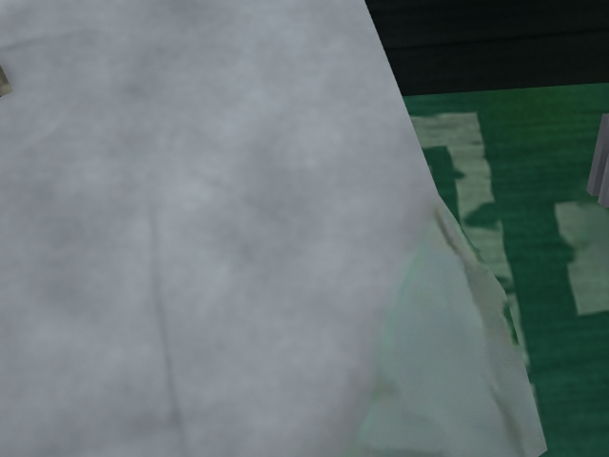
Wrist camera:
(1) Is point (218, 381) nearer to the point the photo was taken from than point (550, 105)? Yes or no?
Solution: Yes
(2) How far into the scene is point (389, 23), counting from the camera in metres? Answer in a sentence.
Solution: Its depth is about 0.414 metres.
(3) Point (500, 226) is how far from the camera in metres? Answer in a sentence.
Solution: Point (500, 226) sits about 0.365 metres away.
(4) How far does point (55, 92) lie from the point of view of this shot in metres? Answer in a sentence.
Solution: It's 0.385 metres away.
(5) Is point (367, 51) or is point (239, 438) the farther one from the camera? Answer in a sentence.
Solution: My answer is point (367, 51).
